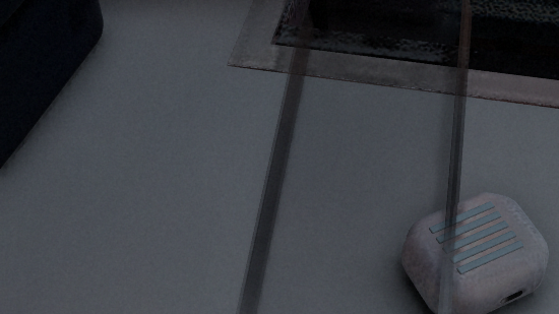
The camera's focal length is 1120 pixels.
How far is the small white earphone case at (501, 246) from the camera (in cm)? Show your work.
True span ≈ 4.1 cm
Endpoints: (498, 307), (504, 196)
Span in pixels = √((504 − 498)² + (307 − 196)²) = 111 px
Depth = focal length × true span / span in pixels = 1120 × 4.1 / 111 = 41.4 cm
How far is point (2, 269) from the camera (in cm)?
41.8
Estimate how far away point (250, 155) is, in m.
0.453
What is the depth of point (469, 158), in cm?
45.0
